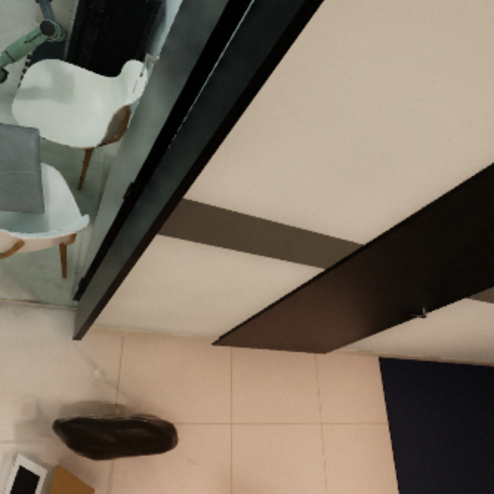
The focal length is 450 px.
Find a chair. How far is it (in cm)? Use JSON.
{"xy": [86, 99], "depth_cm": 217.7}
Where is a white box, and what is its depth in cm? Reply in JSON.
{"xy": [18, 491], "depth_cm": 176.8}
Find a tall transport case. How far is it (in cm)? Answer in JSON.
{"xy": [117, 21], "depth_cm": 218.0}
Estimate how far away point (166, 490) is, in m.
2.104
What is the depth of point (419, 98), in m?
0.934
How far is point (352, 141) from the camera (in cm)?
104.3
